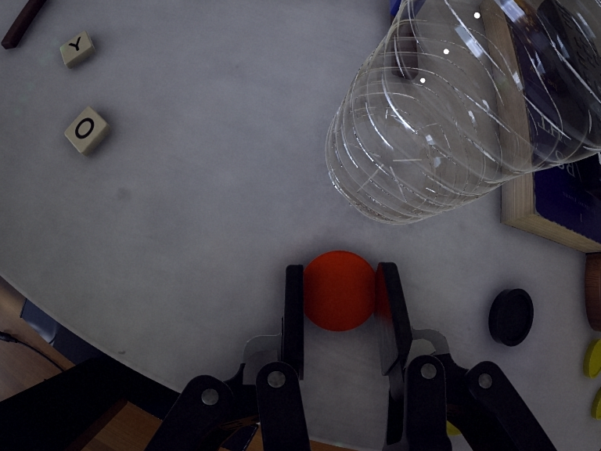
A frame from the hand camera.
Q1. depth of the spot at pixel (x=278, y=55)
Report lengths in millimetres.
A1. 143mm.

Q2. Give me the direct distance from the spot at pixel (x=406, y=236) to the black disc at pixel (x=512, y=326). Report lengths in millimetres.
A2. 83mm.

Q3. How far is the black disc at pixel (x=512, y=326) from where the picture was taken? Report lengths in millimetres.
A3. 134mm.

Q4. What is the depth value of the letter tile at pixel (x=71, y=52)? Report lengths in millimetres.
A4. 121mm.

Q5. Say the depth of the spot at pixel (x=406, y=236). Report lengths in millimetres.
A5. 138mm.

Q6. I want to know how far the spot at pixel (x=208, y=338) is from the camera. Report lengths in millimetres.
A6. 119mm.

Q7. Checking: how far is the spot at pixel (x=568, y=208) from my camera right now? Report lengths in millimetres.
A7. 124mm.

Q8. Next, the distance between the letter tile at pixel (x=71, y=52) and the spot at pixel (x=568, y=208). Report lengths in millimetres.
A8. 290mm.

